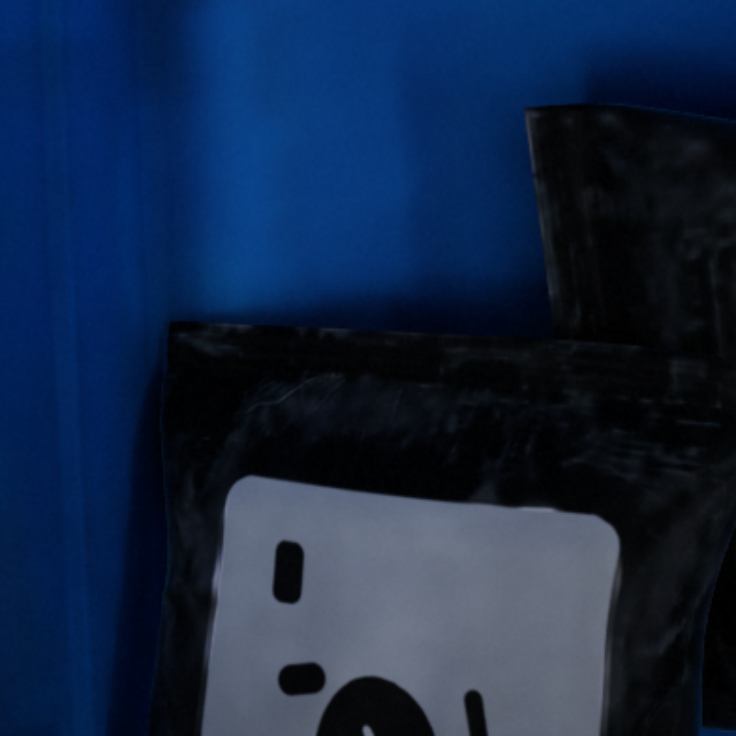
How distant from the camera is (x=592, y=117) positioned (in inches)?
7.03

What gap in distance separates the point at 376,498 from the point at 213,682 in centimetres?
3.4

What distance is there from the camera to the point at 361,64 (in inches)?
7.95

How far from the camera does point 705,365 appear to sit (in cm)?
16.9

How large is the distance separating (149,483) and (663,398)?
0.264ft

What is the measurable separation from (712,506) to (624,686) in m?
0.023

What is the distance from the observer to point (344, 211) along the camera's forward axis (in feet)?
0.675

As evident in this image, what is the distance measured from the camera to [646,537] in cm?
16.2

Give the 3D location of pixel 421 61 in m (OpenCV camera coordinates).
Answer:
(0.008, -0.044, 0.201)

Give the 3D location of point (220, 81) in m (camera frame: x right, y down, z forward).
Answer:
(-0.022, -0.042, 0.204)

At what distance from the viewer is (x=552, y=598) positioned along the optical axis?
0.165m

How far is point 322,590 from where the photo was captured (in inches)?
7.09

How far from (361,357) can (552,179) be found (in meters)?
0.036

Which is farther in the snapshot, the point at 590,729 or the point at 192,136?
the point at 192,136

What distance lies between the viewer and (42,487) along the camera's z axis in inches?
7.24

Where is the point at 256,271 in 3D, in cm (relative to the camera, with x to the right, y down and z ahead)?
(-1.7, -1.4, 20.9)

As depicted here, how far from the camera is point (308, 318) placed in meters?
0.209

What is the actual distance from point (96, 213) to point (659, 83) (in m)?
0.081

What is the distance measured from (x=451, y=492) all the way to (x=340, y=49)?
6.9cm

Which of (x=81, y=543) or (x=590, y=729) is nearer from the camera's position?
(x=590, y=729)

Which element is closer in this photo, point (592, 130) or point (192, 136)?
point (592, 130)
